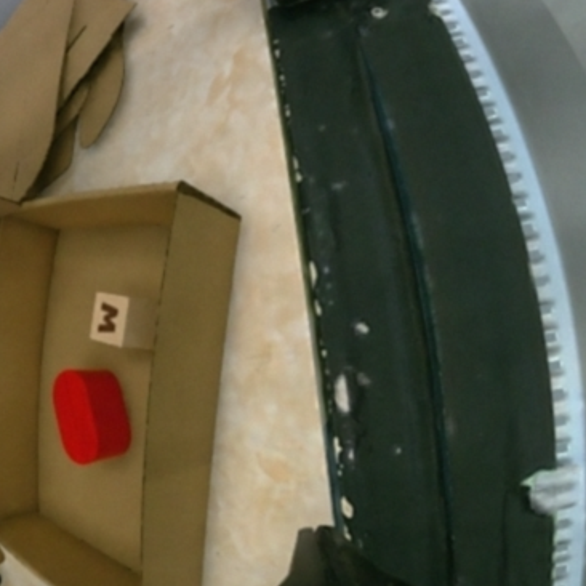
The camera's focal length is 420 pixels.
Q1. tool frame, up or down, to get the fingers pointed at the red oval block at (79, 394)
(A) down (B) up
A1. (A) down

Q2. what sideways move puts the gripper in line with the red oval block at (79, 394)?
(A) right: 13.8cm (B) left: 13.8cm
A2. (B) left: 13.8cm

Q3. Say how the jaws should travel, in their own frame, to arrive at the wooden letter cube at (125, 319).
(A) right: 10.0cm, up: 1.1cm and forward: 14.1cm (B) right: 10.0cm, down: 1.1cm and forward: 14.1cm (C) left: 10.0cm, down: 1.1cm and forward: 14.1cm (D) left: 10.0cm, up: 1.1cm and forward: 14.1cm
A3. (C) left: 10.0cm, down: 1.1cm and forward: 14.1cm

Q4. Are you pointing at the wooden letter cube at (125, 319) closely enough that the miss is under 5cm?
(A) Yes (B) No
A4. (B) No

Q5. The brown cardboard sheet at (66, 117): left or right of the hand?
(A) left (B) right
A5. (A) left

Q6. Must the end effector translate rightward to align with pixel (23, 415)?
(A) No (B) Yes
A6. (A) No

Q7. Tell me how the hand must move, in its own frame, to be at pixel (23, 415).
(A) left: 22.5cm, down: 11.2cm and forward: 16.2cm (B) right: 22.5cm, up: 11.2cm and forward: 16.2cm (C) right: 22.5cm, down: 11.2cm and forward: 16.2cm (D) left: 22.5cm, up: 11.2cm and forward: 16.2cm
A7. (A) left: 22.5cm, down: 11.2cm and forward: 16.2cm

